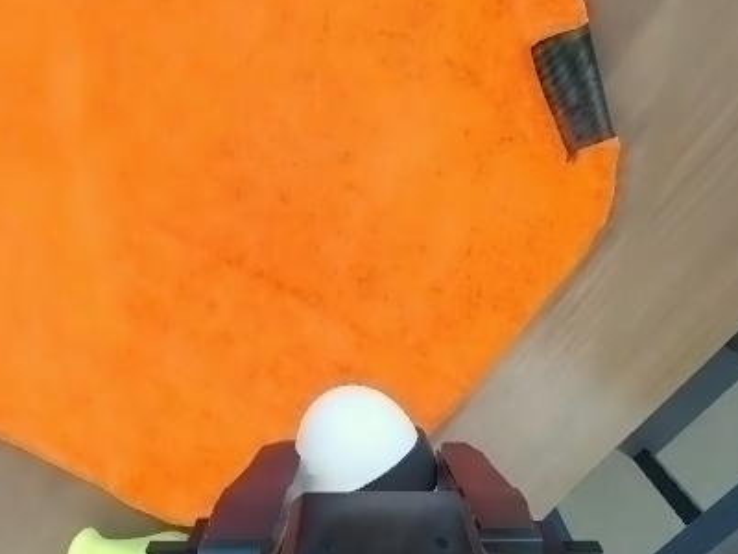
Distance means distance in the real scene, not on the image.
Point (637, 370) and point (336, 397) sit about 15.5 cm from each other.
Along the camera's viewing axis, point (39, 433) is 23.4 cm out.
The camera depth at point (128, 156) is 20.6 cm.
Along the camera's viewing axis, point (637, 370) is 23.0 cm out.
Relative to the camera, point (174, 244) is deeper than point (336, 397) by 7.7 cm.
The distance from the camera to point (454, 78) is 20.0 cm.
